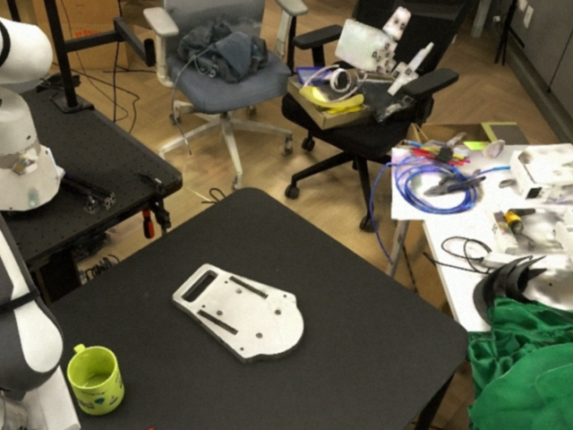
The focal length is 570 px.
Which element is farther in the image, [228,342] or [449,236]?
[449,236]

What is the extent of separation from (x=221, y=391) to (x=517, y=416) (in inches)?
20.96

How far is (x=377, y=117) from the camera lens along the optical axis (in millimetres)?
2188

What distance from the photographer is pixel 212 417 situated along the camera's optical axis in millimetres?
1037

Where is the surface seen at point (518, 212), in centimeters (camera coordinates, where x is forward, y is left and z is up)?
(146.9, -59.2, 0.6)

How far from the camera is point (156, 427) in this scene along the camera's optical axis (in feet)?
3.338

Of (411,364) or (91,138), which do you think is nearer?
(411,364)

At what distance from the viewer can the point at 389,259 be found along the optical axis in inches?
71.18

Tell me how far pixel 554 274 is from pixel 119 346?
1010mm

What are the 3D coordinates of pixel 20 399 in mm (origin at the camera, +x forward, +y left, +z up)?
(1041, 494, -341)

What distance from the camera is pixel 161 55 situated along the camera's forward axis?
2.348 meters

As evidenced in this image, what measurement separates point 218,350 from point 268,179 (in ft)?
5.389

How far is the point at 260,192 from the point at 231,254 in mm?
235

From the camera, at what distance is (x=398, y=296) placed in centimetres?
127.0

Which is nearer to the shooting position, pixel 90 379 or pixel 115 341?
pixel 90 379

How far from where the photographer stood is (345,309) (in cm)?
123.4

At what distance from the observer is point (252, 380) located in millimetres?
1098
